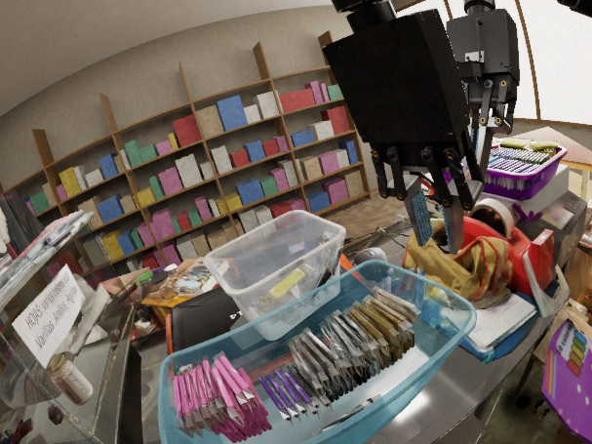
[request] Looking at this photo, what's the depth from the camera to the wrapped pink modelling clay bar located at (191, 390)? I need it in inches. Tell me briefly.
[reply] 11.1 in from the camera.
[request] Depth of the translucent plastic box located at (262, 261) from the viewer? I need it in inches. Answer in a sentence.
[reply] Its depth is about 19.9 in.
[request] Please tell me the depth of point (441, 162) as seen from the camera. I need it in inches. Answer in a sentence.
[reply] It's about 8.2 in away.
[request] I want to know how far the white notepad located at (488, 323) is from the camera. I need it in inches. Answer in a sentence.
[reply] The white notepad located at (488, 323) sits about 13.3 in away.
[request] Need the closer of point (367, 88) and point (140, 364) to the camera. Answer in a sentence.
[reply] I'd say point (367, 88).
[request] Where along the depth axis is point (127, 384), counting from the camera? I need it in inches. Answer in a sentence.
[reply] The depth is 14.5 in.
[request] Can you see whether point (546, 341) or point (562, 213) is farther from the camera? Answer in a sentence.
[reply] Point (546, 341) is further.
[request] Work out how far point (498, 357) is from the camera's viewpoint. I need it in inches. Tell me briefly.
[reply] Roughly 11.3 in.
